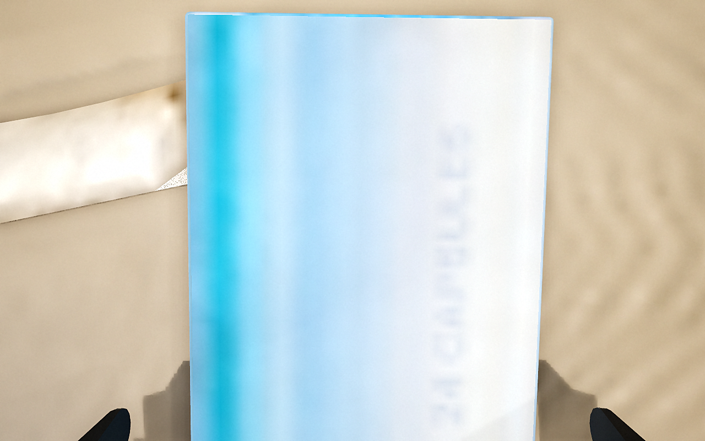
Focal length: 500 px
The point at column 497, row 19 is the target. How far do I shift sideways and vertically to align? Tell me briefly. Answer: 26 mm right and 67 mm up.
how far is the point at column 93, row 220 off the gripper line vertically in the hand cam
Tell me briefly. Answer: Should be 20 mm up.
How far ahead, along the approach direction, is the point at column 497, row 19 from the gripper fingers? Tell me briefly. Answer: 27 mm along the approach axis.
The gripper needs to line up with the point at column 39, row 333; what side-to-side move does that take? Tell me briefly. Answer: 80 mm left to line up with the point at column 39, row 333.
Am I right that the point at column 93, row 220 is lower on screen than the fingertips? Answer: No.
